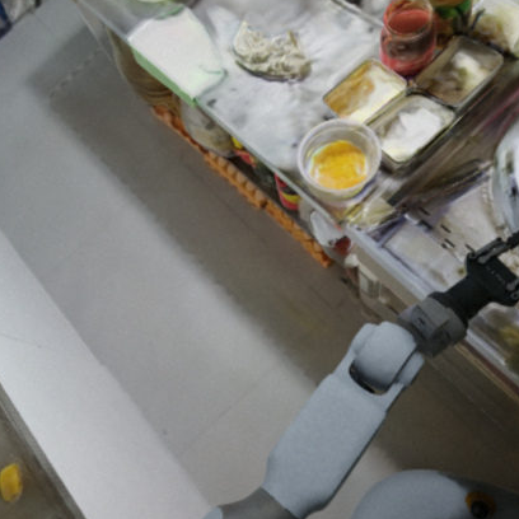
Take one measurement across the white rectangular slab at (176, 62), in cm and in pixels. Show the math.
Physical size ≈ 14.4 cm
Opposite edges: (159, 80), (204, 34)
Size in the image = √((204 - 159)² + (80 - 34)²) = 64 px
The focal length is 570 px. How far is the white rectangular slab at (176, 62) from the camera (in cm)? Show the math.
Depth = focal length × physical size / size in the image = 570 × 14.4 / 64 = 128.2 cm
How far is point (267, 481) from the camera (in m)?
0.756
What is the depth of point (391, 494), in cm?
136.4
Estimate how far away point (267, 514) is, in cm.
72.6
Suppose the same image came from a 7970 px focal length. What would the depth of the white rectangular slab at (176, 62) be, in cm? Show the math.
Depth = focal length × physical size / size in the image = 7970 × 14.4 / 64 = 1793.2 cm
